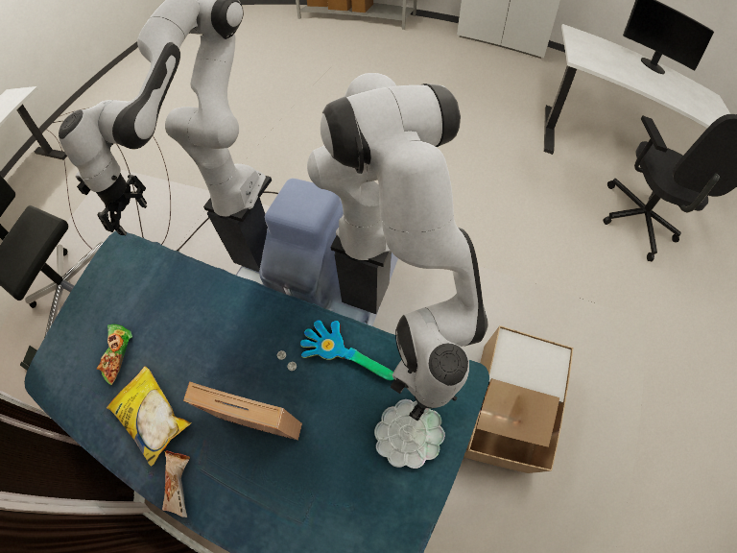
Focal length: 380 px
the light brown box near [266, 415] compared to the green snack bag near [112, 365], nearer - the light brown box
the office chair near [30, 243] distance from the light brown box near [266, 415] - 1741 mm
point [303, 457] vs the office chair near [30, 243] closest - point [303, 457]
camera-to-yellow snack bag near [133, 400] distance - 868 mm
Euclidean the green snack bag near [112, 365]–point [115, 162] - 607 mm
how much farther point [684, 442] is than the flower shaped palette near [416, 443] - 505 mm
